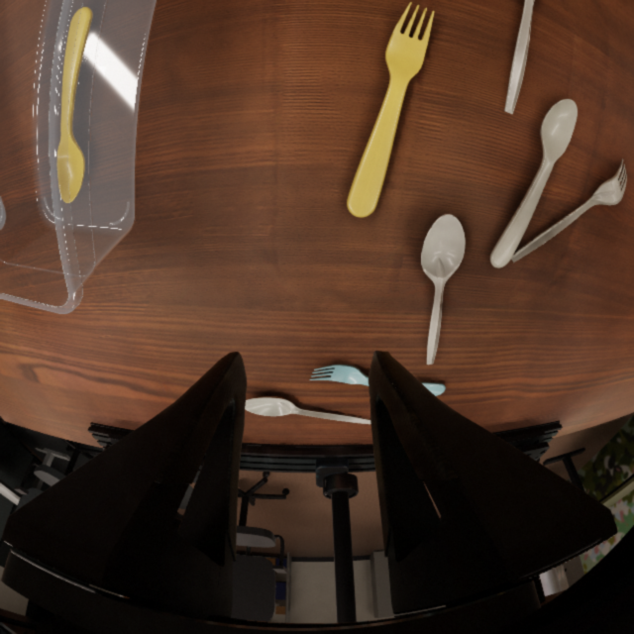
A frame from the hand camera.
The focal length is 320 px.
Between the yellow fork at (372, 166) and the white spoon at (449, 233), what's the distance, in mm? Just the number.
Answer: 79
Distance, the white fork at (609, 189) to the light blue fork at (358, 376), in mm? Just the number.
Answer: 310
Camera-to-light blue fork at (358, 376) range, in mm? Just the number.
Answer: 315
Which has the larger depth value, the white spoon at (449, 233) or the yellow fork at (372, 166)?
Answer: white spoon
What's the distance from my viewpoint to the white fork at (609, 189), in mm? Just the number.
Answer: 176
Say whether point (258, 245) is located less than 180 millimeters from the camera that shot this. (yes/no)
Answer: no
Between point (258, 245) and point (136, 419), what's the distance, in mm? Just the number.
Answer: 333
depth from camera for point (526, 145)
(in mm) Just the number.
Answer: 179
